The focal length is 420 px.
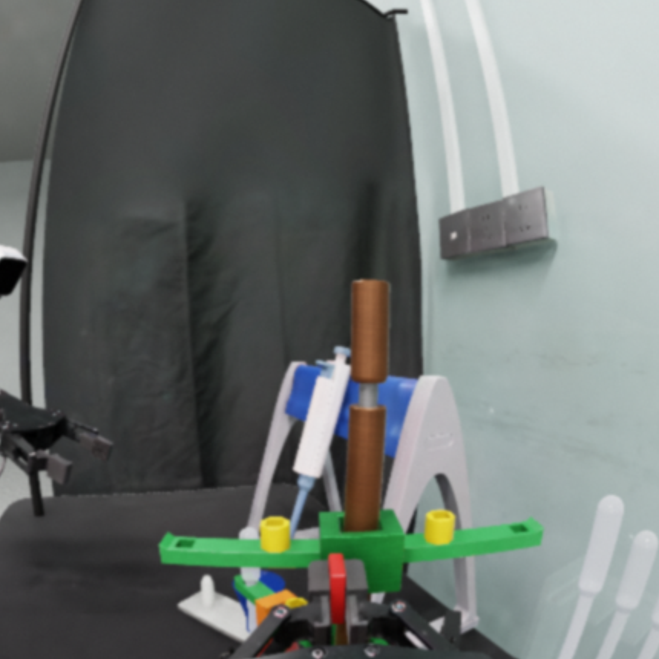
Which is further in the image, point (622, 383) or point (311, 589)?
point (622, 383)

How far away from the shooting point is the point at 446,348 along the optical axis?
864 mm

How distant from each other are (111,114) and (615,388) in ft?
3.264

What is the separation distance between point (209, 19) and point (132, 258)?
56.9cm

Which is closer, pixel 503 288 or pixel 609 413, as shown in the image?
pixel 609 413

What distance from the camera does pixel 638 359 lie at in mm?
486

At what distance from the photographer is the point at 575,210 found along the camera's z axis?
58.1cm

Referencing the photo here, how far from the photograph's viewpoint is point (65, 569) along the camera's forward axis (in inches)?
16.13

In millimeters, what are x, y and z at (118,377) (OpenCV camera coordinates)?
(-390, 83, 712)

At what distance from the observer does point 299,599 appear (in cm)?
21.1

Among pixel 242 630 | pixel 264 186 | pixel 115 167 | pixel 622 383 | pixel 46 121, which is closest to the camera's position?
pixel 242 630

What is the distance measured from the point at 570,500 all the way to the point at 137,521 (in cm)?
71.3

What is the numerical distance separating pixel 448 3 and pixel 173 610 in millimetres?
1253

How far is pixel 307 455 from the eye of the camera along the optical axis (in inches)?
16.18

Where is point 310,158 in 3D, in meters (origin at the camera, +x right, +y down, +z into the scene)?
(-0.034, -0.359, 0.839)

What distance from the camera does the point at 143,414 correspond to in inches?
28.48

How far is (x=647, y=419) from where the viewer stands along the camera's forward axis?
1.522 ft

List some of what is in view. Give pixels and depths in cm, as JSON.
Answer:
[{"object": "brown stand pole", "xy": [376, 342], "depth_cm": 16.8}]
